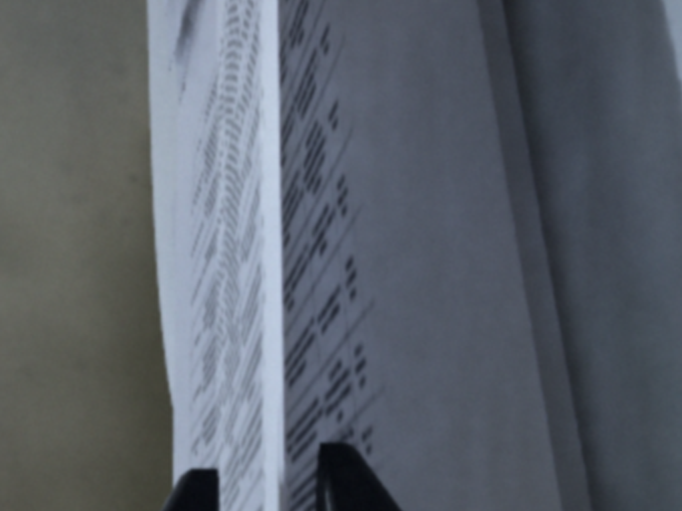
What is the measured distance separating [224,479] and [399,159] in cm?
11.9

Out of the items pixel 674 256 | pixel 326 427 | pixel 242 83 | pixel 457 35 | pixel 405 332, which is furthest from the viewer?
pixel 242 83

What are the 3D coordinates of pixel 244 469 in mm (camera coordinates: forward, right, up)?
(243, -19, -42)

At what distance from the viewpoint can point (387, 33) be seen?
20.6 cm

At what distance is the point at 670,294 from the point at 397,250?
3.12 inches

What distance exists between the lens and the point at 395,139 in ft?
0.666

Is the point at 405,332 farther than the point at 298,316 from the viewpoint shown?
No

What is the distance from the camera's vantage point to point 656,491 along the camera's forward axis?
0.430 ft

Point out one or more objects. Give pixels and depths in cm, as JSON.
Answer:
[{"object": "printed sheet", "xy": [236, 145], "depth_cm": 28.3}]

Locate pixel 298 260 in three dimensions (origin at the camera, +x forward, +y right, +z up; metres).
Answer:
(0.274, -0.009, -0.001)

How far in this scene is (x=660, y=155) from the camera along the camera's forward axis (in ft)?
0.423

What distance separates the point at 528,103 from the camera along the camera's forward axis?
0.162 meters

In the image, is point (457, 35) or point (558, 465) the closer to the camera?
point (558, 465)

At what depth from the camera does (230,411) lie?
0.280m

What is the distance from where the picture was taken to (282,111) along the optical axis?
0.287 m

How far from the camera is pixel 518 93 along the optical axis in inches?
6.24

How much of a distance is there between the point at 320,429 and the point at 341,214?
0.157ft

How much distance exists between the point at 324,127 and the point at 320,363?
0.048 metres
